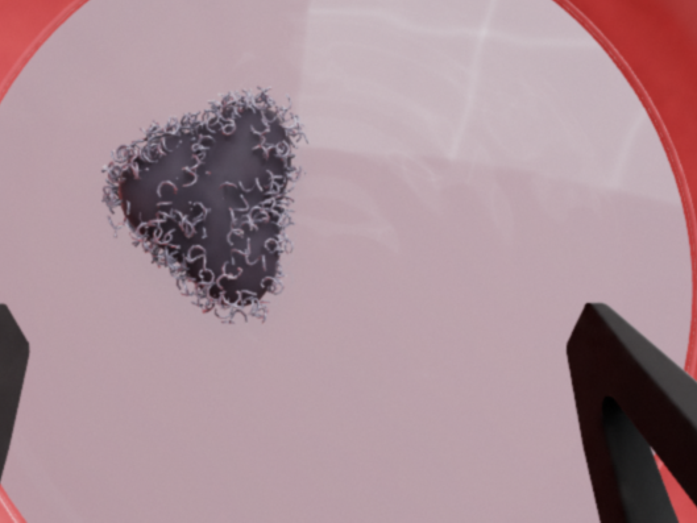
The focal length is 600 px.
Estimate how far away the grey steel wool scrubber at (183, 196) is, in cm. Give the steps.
True size ≈ 6.3 cm
Edges: (110, 185), (290, 212)
Size in pixels = √((290 - 110)² + (212 - 185)²) = 182 px
Depth = focal length · true size / size in pixels = 600 · 6.3 / 182 = 20.8 cm
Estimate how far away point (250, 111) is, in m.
0.210
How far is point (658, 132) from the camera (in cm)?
21.6
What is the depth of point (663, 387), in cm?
8.0
